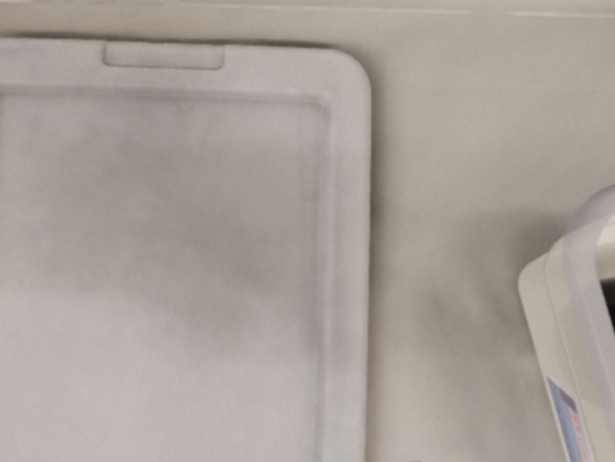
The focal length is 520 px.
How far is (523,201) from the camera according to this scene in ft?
0.832

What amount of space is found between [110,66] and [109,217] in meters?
0.073

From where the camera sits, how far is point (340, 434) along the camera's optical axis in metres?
0.238

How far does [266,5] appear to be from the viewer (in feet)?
0.876

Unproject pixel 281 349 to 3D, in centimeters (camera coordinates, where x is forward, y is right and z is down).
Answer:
(24.8, -1.1, 5.6)

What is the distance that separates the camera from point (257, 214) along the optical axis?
25.3 centimetres

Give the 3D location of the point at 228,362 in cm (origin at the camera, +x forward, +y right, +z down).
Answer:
(24.8, -3.6, 6.2)

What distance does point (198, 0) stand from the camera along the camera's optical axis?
266 millimetres

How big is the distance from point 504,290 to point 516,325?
0.058 feet

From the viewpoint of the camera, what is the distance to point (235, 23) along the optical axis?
26.9 centimetres

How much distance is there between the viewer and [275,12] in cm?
26.8

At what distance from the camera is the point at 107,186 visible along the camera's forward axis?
25.8cm

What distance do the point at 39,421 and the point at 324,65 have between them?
214mm

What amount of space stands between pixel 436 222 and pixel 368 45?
0.097 m

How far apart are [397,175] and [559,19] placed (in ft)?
0.387

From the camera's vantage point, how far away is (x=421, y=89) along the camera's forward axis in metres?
0.261

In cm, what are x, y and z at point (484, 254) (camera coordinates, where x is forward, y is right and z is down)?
(25.3, 8.8, 1.2)
